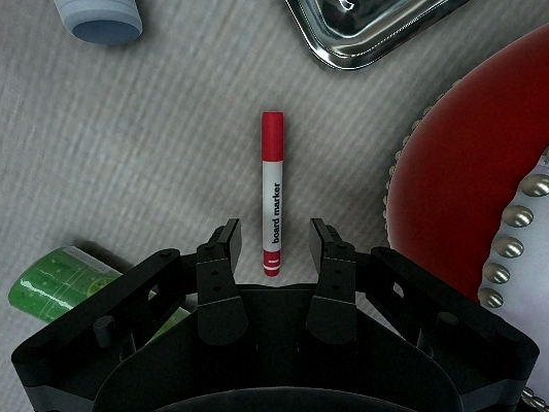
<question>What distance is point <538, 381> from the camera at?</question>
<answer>~11.3 centimeters</answer>
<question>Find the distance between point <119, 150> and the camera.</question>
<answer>~20.1 centimeters</answer>
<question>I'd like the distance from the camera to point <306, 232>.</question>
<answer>~22.5 centimeters</answer>
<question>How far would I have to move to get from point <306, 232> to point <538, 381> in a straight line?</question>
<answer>~15.8 centimeters</answer>
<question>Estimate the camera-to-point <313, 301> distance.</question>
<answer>~6.7 centimeters</answer>
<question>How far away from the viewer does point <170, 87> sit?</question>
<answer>~18.6 centimeters</answer>
